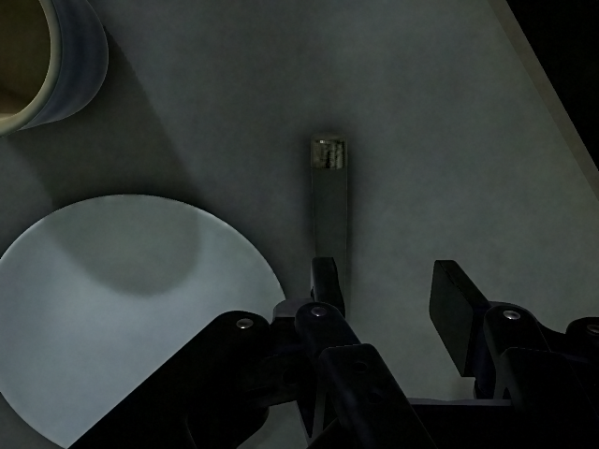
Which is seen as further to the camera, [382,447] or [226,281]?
[226,281]

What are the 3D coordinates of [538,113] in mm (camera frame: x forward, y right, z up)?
(231, 112, 52)

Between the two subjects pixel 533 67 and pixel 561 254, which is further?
pixel 561 254

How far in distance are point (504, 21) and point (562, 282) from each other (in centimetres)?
13.5

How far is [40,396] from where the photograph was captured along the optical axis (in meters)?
0.238

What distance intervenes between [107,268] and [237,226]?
6.3 centimetres

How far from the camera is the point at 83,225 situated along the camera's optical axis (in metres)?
0.216

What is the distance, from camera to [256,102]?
21.9 cm

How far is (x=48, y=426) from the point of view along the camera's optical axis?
0.240 meters

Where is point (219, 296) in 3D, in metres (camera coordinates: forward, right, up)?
(0.235, -0.038, -0.035)

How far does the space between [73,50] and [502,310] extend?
150 mm

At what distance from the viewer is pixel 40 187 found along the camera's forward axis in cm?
22.1

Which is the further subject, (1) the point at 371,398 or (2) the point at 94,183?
(2) the point at 94,183

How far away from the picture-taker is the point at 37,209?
0.734 ft

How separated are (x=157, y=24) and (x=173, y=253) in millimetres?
99

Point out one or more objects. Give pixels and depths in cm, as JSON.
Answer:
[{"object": "spoon", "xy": [324, 207], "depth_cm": 22.2}]

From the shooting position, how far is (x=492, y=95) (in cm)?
22.6

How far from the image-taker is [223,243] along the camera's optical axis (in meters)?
0.223
